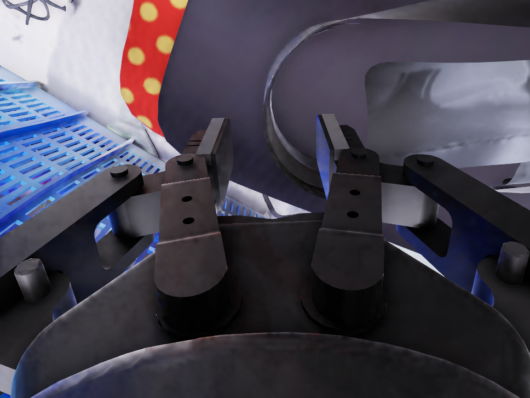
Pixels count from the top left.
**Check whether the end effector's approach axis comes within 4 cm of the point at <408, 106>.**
no

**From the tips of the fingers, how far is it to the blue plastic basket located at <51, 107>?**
about 36.0 cm

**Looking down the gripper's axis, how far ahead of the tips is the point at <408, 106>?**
about 1.6 cm

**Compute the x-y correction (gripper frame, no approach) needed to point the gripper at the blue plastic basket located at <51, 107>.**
24.1 cm left / 7.1 cm down

